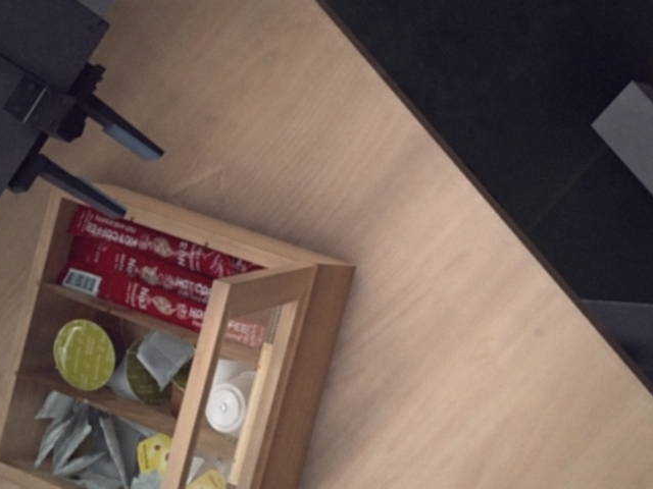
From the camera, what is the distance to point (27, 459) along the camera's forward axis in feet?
6.20

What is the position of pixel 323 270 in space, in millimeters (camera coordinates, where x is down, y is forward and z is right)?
(19, 1755, -2)

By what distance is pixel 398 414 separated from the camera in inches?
69.51

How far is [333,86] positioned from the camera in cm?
180.9

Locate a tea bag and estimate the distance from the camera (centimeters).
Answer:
(116,458), 183.3 centimeters

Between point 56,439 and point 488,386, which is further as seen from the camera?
point 56,439

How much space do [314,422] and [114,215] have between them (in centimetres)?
24.1

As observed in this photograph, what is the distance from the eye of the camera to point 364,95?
1794 mm

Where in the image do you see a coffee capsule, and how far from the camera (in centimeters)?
[90,361], 182.7 centimeters

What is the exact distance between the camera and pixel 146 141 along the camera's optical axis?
65.55 inches

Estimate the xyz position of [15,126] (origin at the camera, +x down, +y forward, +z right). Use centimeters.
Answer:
(-7.8, 162.6, -20.5)

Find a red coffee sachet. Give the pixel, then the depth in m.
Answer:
(118,282), 1.816 m

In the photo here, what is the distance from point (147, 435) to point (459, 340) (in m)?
0.26

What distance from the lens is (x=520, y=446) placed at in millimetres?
1711

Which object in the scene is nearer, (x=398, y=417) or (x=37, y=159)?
(x=37, y=159)

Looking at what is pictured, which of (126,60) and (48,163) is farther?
(126,60)

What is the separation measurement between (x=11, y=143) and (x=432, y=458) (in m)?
0.38

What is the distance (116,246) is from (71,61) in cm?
22.3

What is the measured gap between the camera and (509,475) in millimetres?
1715

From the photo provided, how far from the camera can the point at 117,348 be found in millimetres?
1833
